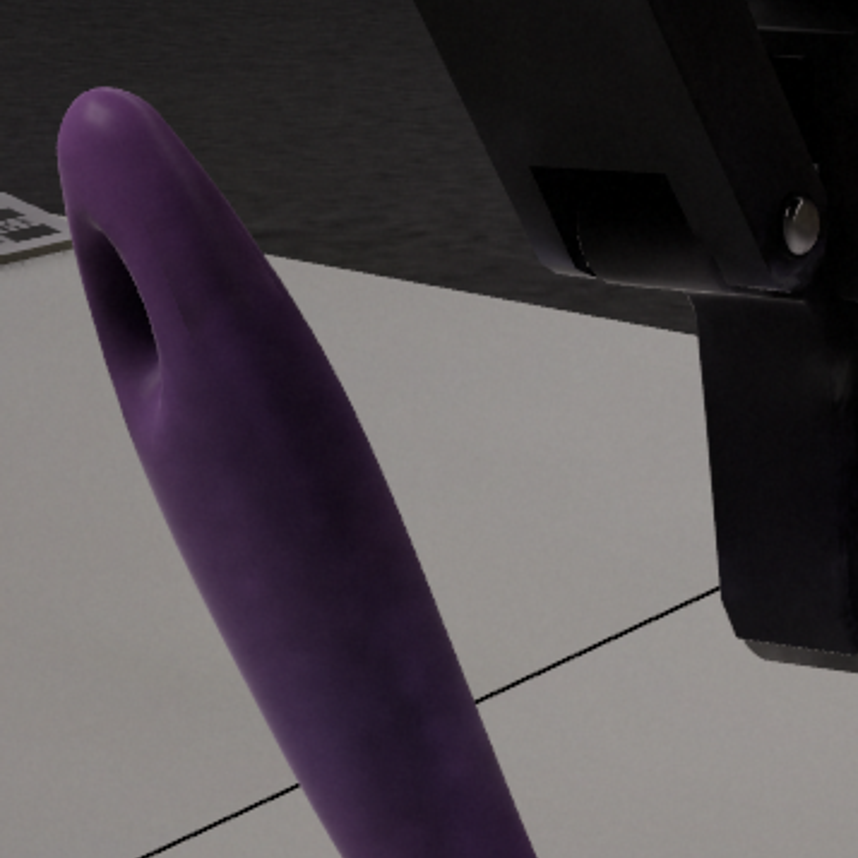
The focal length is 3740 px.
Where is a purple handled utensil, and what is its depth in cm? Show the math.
Position in the image: (313, 503)
Opposite edges: (177, 546), (377, 458)
Span in the image = sqrt((377 - 177)^2 + (546 - 458)^2) = 219 px
Physical span: about 2.4 cm
Depth = focal length * physical span / span in the image = 3740 * 2.4 / 219 = 41.0 cm
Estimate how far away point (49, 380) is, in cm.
136.2
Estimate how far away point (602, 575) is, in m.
1.12
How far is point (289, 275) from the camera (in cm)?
147.2
